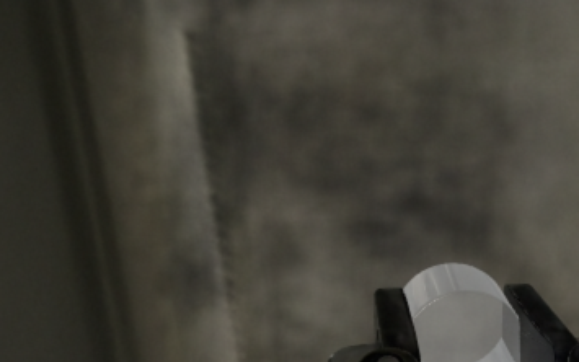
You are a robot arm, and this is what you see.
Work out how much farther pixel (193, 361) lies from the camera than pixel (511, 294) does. 3.7 centimeters
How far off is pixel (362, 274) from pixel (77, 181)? 8.7 centimeters
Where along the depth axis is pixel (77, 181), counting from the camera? 15.2 centimeters
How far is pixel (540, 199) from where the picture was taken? 18.5 centimeters
